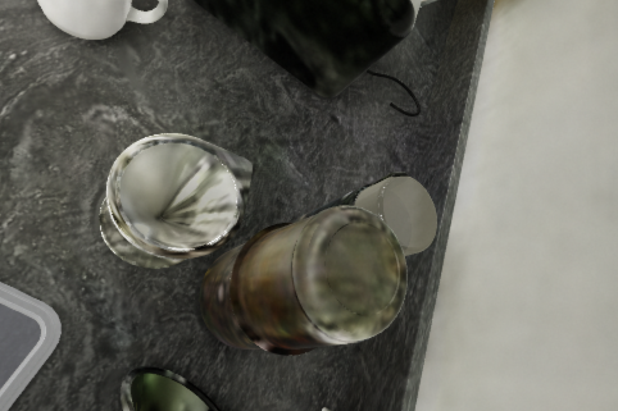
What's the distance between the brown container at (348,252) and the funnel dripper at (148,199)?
About 219 mm

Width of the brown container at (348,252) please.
About 98 mm

